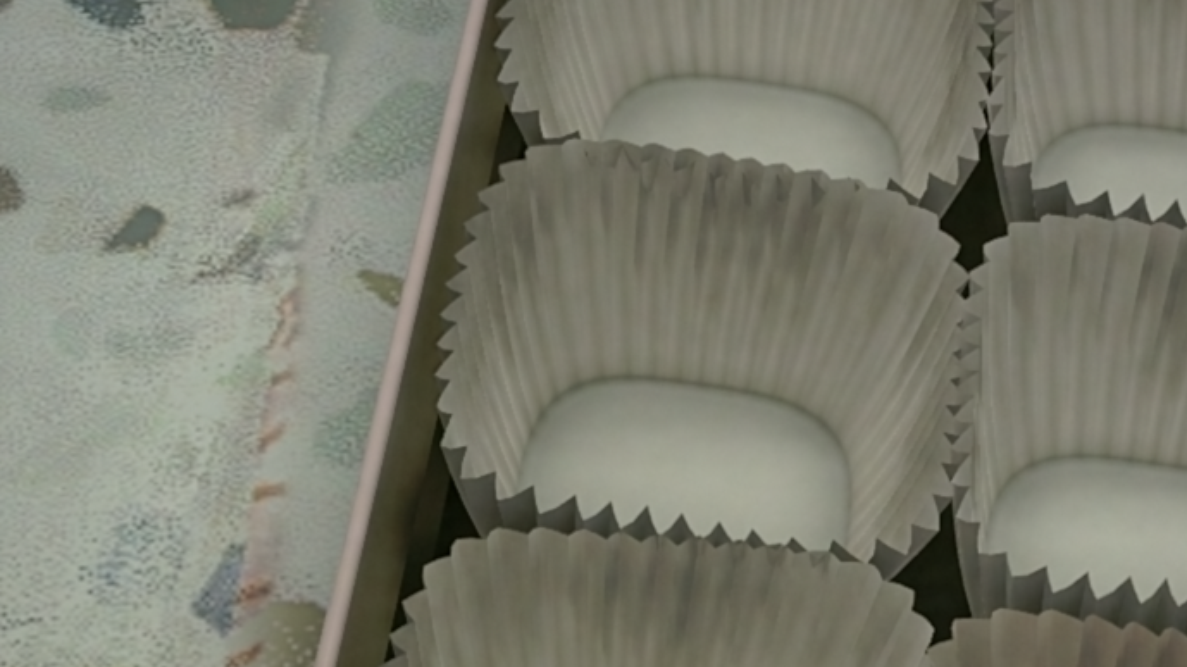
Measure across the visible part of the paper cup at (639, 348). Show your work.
True span ≈ 6.0 cm
Edge pixels: (443, 328), (957, 381)
Span in the image = √((957 − 443)² + (381 − 328)²) = 517 px
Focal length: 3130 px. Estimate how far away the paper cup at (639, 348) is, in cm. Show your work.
Distance = focal length × true span / span in the image = 3130 × 6.0 / 517 = 36.3 cm
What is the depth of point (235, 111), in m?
0.423
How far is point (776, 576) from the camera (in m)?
0.341
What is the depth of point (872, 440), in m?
0.383
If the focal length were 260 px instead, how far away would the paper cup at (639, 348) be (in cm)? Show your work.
Distance = focal length × true span / span in the image = 260 × 6.0 / 517 = 3.0 cm
